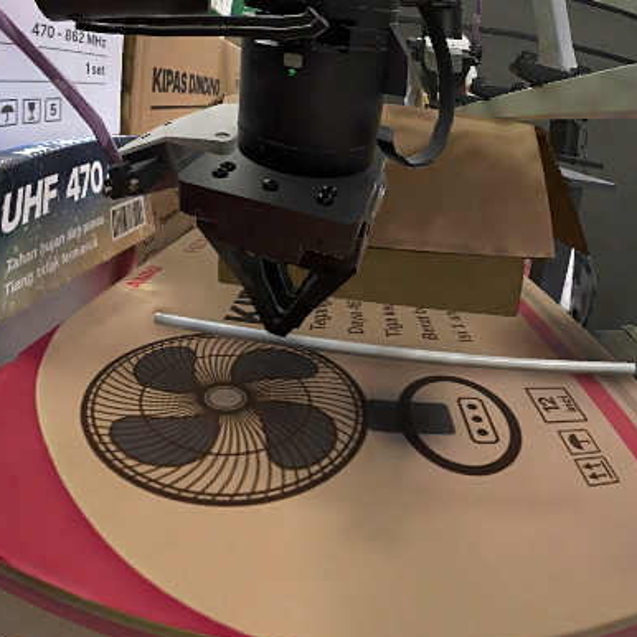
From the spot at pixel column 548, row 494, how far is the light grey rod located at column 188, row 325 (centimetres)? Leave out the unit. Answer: 20.1
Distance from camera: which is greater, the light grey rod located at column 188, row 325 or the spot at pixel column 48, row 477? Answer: light grey rod located at column 188, row 325
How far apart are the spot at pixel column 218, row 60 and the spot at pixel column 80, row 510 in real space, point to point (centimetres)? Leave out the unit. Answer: 52.9
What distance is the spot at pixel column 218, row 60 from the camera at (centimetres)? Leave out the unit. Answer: 47.1
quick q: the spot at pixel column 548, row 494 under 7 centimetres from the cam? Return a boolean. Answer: false
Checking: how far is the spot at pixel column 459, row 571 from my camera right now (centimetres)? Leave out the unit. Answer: 11.9
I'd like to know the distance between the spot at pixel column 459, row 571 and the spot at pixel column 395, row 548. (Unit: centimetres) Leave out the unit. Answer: 2.2
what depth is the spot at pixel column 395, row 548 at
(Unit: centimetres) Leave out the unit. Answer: 12.7
